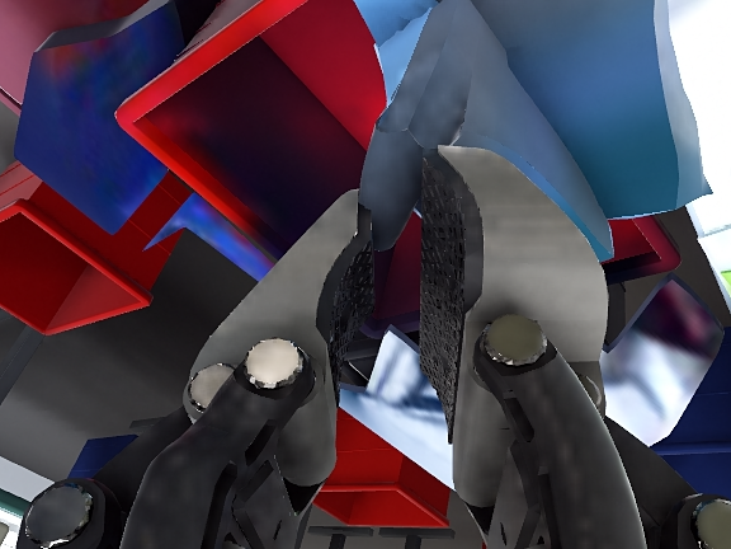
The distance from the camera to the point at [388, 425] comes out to 967 mm.
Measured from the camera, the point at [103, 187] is 914 mm away.
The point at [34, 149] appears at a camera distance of 926 mm.
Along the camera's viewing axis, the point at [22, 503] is 1603 mm out.
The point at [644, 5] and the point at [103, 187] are 895 mm apart.
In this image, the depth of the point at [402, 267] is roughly 880 mm.
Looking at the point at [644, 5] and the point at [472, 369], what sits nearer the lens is the point at [472, 369].
